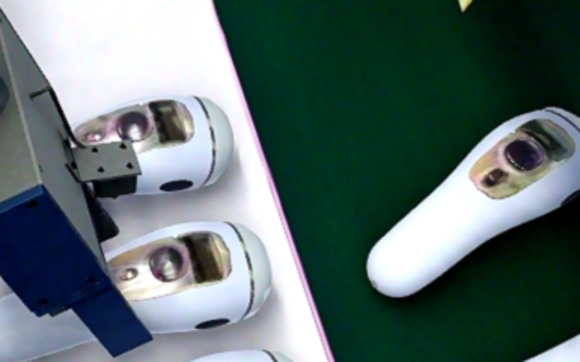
Prompt: If you stretched a string from point 329,245 straight to point 372,47, how long would it be? I need it in inches. No need to be exact. Digits only.
Response: 7

Prompt: distance camera point 20,340
I need it in inches. No need to be exact. Digits only.
Response: 29

Prompt: Point 329,245 — depth? I need it in inches. No need to be exact. Digits only.
Response: 32

Prompt: Is point 372,47 out past 19 in from the camera?
Response: Yes.

Prompt: How far back is point 154,282 relative to point 17,122, as seen by the camera? I need it in inches. No need to be exact. Digits only.
Response: 5

